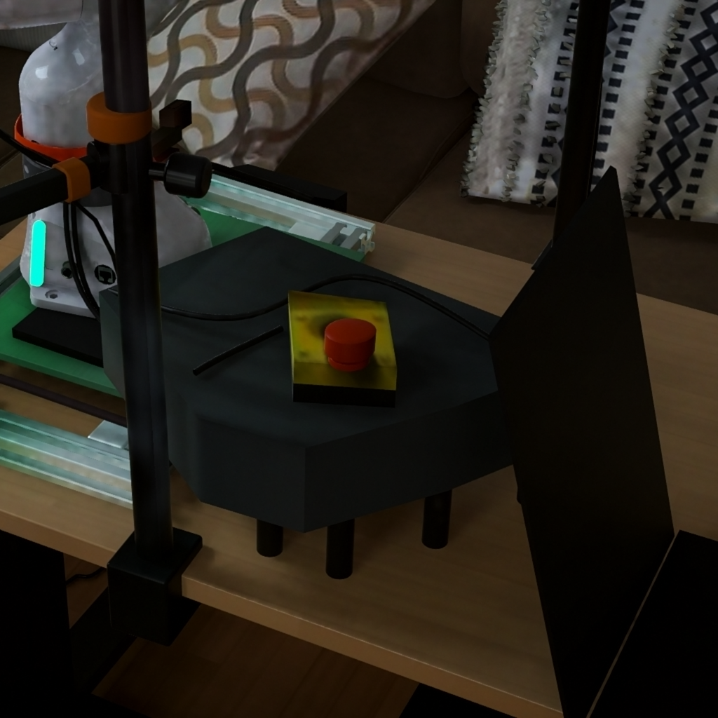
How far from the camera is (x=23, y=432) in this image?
1.64 m

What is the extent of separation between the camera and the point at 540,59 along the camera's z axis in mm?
2496

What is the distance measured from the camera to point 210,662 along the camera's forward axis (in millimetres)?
2446

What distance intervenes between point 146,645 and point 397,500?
1063 mm

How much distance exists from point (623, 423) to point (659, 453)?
9.4cm

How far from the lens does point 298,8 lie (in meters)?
2.55

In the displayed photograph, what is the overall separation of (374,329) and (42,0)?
45.0cm

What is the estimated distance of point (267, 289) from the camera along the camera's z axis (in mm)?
1608

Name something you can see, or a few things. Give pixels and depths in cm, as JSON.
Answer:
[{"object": "thin black panel", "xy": [601, 460], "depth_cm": 135.9}]

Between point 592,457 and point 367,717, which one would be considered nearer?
point 592,457

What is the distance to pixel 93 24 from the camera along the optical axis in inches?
64.32

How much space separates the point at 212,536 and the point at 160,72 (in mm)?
1227

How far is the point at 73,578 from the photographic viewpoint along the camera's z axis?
8.416 feet

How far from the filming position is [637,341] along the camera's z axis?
4.664 ft

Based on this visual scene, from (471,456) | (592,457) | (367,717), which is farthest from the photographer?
(367,717)

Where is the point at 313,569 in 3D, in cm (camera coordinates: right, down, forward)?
(-3.9, 18.3, 153.3)

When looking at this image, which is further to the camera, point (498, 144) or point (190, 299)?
point (498, 144)

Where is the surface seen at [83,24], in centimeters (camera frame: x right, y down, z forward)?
(-26.1, -31.7, 166.3)
